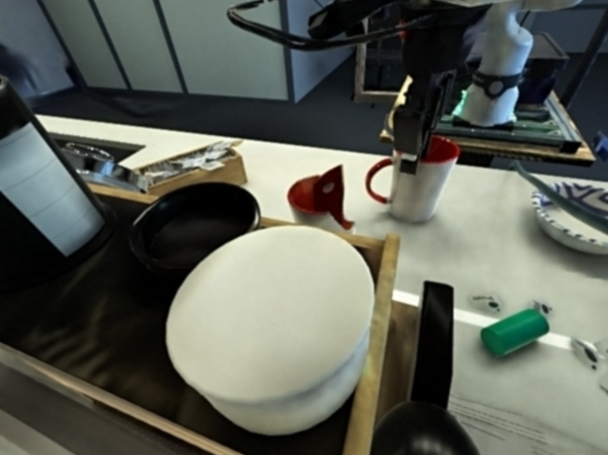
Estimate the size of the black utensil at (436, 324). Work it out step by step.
Actual size ≈ 5.9 cm
Edge pixels: (427, 401), (441, 283)
Size in the image = √((441 − 427)² + (401 − 283)²) = 119 px
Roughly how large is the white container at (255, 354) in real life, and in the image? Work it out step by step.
Actual size ≈ 6.2 cm
Edge pixels: (210, 402), (349, 244)
Size in the image = √((349 − 210)² + (402 − 244)²) = 210 px
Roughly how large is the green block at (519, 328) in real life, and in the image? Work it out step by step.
Actual size ≈ 6.6 cm
Edge pixels: (485, 345), (544, 317)
Size in the image = √((544 − 485)² + (345 − 317)²) = 65 px
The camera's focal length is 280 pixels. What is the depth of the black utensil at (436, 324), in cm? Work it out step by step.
Depth = focal length × actual size ÷ size in the image = 280 × 5.9 ÷ 119 = 13.9 cm
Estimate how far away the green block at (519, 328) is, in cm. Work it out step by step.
Depth = focal length × actual size ÷ size in the image = 280 × 6.6 ÷ 65 = 28.4 cm
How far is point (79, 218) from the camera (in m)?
0.152
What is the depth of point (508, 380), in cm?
27.9
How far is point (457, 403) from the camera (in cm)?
26.6
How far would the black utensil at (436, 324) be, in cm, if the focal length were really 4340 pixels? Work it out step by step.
Depth = focal length × actual size ÷ size in the image = 4340 × 5.9 ÷ 119 = 215.2 cm
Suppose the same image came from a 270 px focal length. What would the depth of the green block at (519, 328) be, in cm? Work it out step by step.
Depth = focal length × actual size ÷ size in the image = 270 × 6.6 ÷ 65 = 27.4 cm
